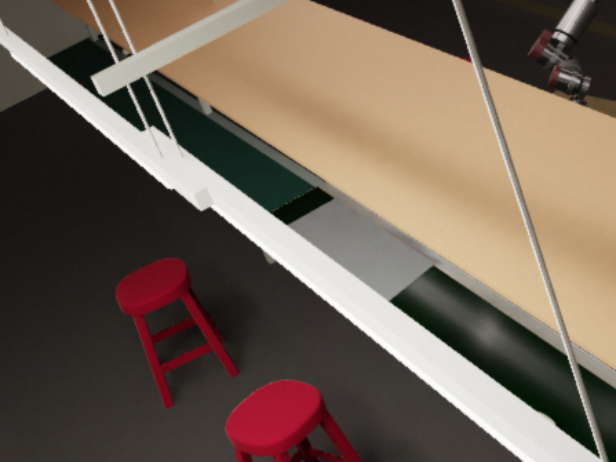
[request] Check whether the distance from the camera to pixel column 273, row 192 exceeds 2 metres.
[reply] Yes.
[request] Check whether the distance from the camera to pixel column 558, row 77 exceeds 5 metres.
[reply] No.
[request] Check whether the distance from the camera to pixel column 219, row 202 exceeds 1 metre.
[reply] Yes.
